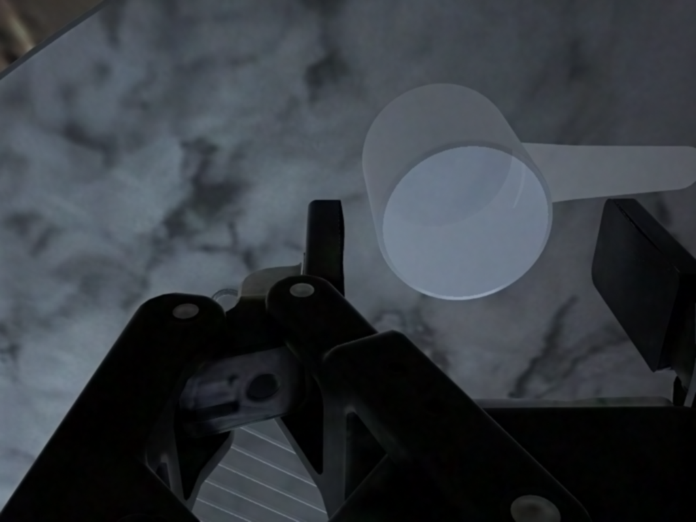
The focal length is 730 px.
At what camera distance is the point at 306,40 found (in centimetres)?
20.4

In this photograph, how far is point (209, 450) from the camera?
11.9 centimetres

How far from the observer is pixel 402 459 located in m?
0.09

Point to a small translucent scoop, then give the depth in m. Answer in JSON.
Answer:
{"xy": [442, 169], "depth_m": 0.172}

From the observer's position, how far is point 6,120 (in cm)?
21.2

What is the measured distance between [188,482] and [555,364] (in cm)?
17.7

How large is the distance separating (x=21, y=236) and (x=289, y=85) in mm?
98

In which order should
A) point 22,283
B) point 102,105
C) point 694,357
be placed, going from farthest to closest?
point 22,283 → point 102,105 → point 694,357

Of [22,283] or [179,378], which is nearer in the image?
[179,378]

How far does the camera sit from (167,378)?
100mm

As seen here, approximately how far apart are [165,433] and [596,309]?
0.615 ft

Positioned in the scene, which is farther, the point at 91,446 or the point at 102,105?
the point at 102,105

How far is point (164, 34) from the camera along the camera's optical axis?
20.2cm

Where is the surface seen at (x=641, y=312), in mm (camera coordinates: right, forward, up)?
(59, 146, -10)

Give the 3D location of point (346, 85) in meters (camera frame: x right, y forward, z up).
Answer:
(0.000, 0.210, 0.051)

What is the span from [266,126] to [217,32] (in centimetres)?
2.9

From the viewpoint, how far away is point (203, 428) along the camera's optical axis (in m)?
0.12

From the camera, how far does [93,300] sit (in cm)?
24.1
